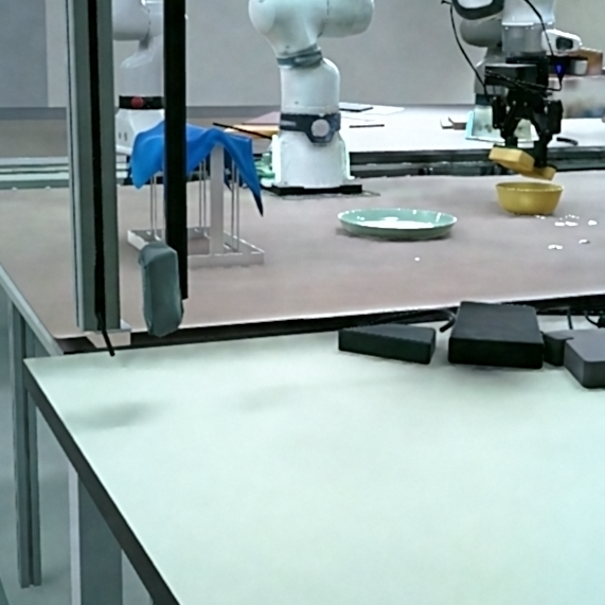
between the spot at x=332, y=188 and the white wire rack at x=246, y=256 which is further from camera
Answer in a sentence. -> The spot at x=332, y=188 is further.
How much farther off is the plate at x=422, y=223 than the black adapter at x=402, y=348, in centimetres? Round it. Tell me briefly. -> Close to 80 cm.
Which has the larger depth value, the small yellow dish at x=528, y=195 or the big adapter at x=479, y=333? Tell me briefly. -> Farther: the small yellow dish
